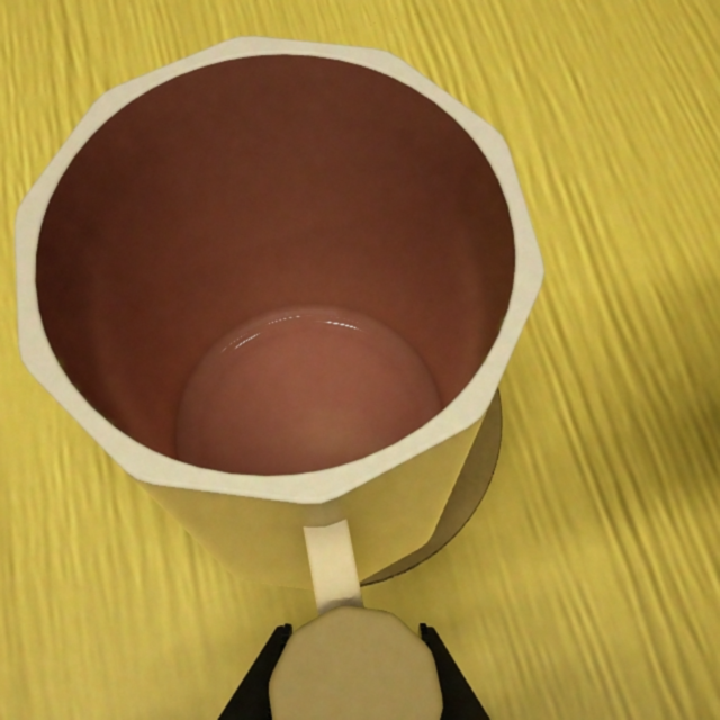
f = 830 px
**How far is point (368, 429) from where the picture was taken?**
22.0 cm

**How far is the tan cup at (374, 246) from where the picture was taken?**
19.4 cm

**How far is point (269, 258) from where the picture was taken?**
20.4 cm

**How far is point (536, 415) from where the picture was taken?**
24.7 cm

**How far is point (713, 74) from where the picture was taken?**
29.4 cm

**How far is point (89, 613) from where the picture was taken?**
22.7 cm

**What depth would a depth sensor at the camera report for point (667, 362)?**
25.4 cm

